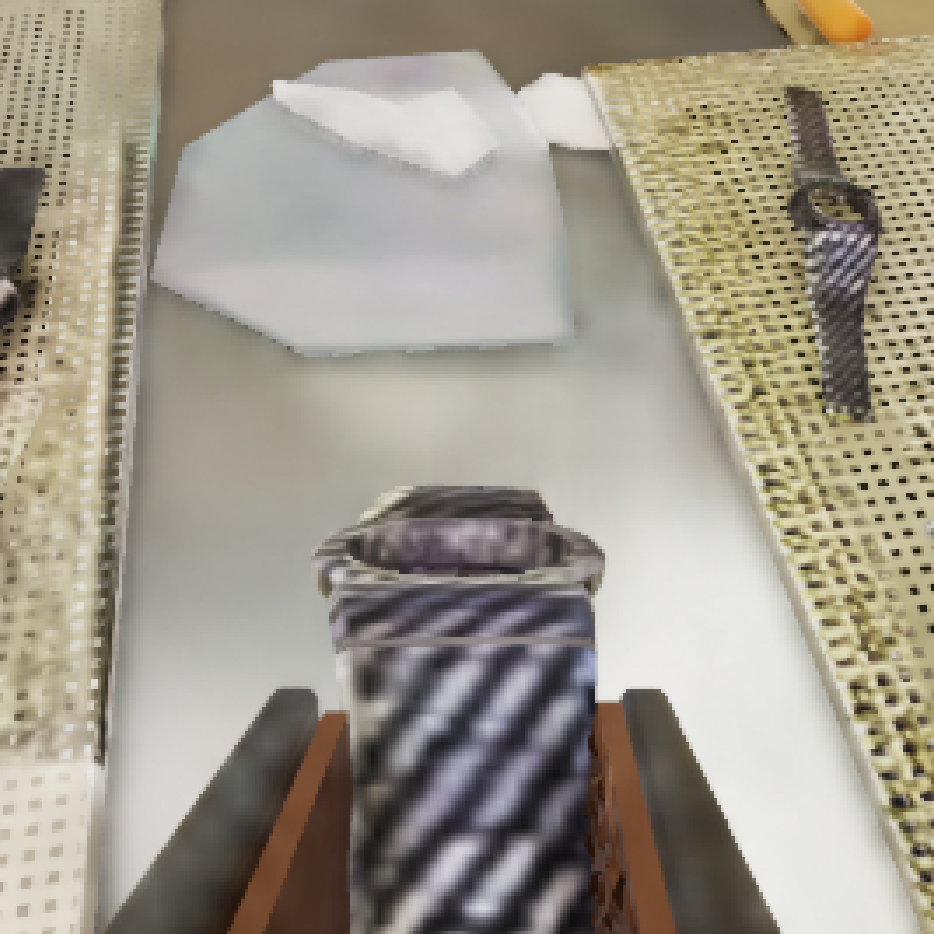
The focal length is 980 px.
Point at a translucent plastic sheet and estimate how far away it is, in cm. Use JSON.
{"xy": [334, 260], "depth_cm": 40.2}
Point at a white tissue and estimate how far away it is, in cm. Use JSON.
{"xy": [460, 134], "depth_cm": 44.1}
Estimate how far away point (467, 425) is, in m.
0.355
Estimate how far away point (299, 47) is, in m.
0.498
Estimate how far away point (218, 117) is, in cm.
46.4
